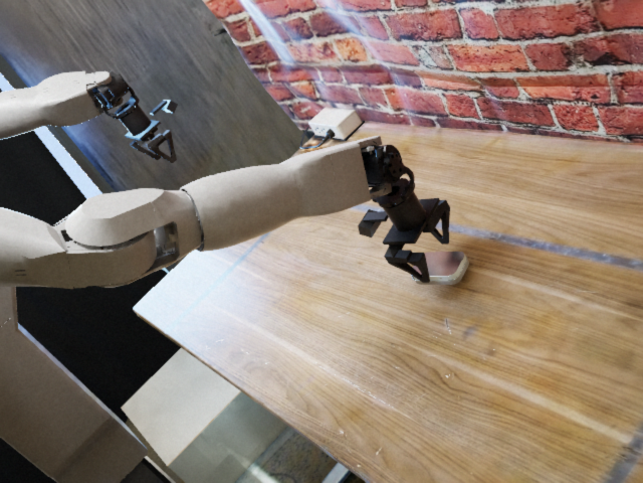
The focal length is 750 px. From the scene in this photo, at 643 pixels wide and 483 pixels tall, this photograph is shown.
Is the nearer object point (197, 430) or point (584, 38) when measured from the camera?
point (584, 38)

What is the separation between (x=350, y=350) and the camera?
4.254ft

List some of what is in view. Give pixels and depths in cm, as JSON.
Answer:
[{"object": "white power outlet box", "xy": [335, 119], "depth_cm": 193.3}]

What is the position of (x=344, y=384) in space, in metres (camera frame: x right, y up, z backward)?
(0.037, -0.236, -1.240)

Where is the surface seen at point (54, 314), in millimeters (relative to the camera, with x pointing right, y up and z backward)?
(-1013, -277, -2860)

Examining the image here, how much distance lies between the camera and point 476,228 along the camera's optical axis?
1.36 metres

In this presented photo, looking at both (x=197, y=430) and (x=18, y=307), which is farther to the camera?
(x=18, y=307)

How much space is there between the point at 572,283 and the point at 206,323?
79.0 cm

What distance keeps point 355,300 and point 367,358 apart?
6.43 inches

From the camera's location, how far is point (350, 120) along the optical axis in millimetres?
1913

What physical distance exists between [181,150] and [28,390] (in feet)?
6.06

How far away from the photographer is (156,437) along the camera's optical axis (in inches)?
98.20

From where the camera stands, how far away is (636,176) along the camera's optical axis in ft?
4.08

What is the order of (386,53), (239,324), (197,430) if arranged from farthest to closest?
(197,430)
(386,53)
(239,324)

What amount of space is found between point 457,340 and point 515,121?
53.5cm

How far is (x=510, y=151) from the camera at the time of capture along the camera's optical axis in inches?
58.75

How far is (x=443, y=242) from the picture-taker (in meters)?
1.33

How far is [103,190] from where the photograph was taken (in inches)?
114.22
